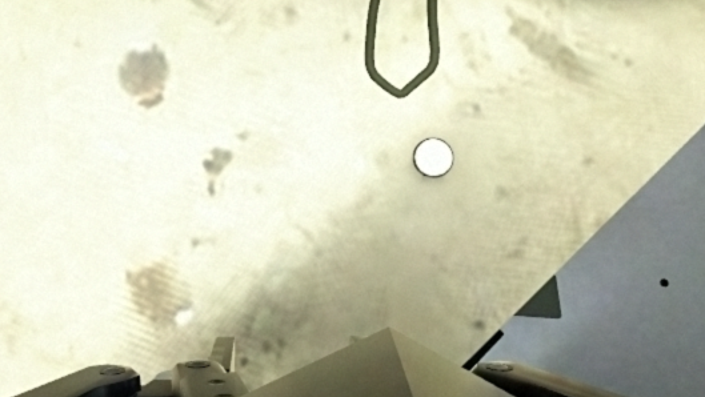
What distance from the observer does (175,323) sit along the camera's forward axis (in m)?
0.237

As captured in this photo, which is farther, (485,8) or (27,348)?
(485,8)

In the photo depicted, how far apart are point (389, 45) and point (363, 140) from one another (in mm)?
40

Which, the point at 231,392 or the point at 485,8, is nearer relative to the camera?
the point at 231,392

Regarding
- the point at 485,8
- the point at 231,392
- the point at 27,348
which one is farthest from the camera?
the point at 485,8

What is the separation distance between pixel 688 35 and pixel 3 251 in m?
0.282

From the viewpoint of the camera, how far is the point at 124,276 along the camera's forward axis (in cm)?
23.5

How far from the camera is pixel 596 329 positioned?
1.222 meters

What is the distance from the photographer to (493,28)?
0.842ft

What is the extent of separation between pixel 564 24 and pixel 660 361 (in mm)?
1124

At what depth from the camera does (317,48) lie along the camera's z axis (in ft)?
0.810

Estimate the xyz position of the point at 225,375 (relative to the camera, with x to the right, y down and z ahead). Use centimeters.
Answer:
(-2.5, 3.4, 12.2)

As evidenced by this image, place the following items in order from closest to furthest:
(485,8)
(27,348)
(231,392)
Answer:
1. (231,392)
2. (27,348)
3. (485,8)

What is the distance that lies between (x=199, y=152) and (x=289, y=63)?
5.0 centimetres

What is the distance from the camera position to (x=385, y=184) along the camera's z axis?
9.80 inches

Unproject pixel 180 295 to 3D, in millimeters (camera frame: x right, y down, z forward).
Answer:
(-66, 37, 237)

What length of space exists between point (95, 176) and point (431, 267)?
134 mm

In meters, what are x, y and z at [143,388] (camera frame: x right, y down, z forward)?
(-0.048, 0.043, 0.142)

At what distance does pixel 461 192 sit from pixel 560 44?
7.1cm

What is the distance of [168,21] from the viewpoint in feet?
0.784

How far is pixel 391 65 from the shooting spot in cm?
25.1

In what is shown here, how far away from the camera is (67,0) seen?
0.234 meters
